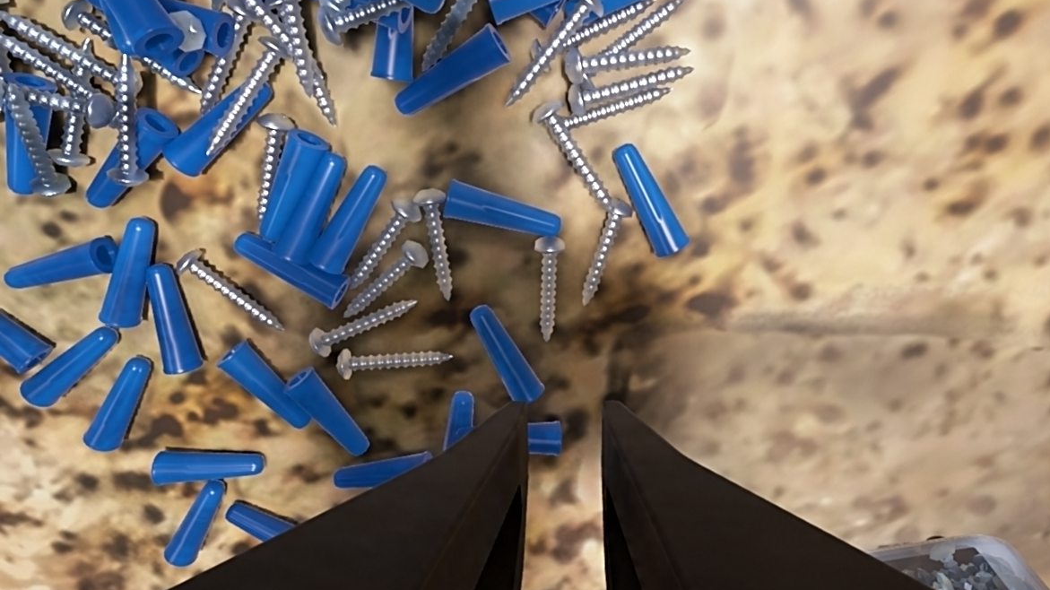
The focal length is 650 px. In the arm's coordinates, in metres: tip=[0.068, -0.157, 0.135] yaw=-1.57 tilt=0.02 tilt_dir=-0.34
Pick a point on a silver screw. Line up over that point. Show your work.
Silver screw: at (541, 246)
Going straight down, the gripper lands at: (566, 292)
Offset right in the picture ≈ -0.006 m
Offset up in the picture ≈ 0.015 m
Picture right, in the arm's axes = (cos(yaw), sin(yaw)) = (cos(-1.57), sin(-1.57)) = (0.001, -1.000)
Picture up, in the arm's axes = (-sin(yaw), cos(yaw)) = (1.000, 0.001)
Move = offset right × picture right + offset up × picture up = -0.006 × (0.001, -1.000) + 0.015 × (1.000, 0.001) = (0.015, 0.006) m
New position = tip + move = (0.068, -0.157) + (0.015, 0.006) = (0.083, -0.151) m
Distance to move = √(0.015² + 0.006²) = 0.016 m
Lined up before moving (within 0.02 m)? 0.016 < 0.02, so yes
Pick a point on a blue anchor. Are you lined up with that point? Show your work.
Blue anchor: at (295, 182)
Going straight down, the gripper lands at: (566, 292)
Offset right in the picture ≈ -0.063 m
Offset up in the picture ≈ 0.031 m
Picture right, in the arm's axes = (cos(yaw), sin(yaw)) = (cos(-1.57), sin(-1.57)) = (0.001, -1.000)
Picture up, in the arm's axes = (-sin(yaw), cos(yaw)) = (1.000, 0.001)
Move = offset right × picture right + offset up × picture up = -0.063 × (0.001, -1.000) + 0.031 × (1.000, 0.001) = (0.031, 0.063) m
New position = tip + move = (0.068, -0.157) + (0.031, 0.063) = (0.099, -0.094) m
Distance to move = √(0.031² + 0.063²) = 0.070 m
Lined up (within 0.02 m)? 0.070 ≥ 0.02, so no
